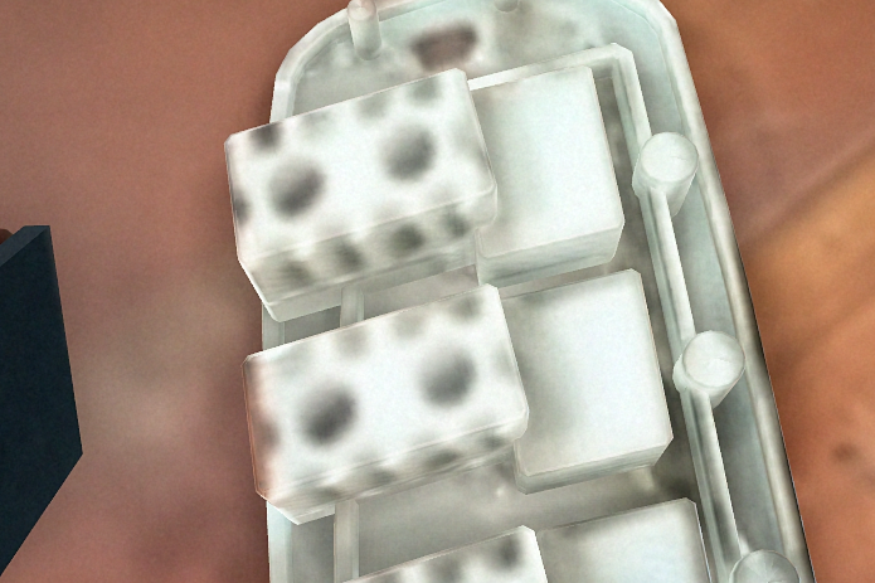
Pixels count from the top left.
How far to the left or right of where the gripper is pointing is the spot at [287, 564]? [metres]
0.019 m left

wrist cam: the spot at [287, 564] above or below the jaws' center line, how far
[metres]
0.025 m down

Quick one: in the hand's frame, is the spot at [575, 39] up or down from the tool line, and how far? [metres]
0.019 m up

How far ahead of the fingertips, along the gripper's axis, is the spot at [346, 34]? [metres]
0.041 m

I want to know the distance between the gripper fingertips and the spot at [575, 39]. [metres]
0.046 m

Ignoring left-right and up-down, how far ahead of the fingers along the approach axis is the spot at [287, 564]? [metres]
0.005 m

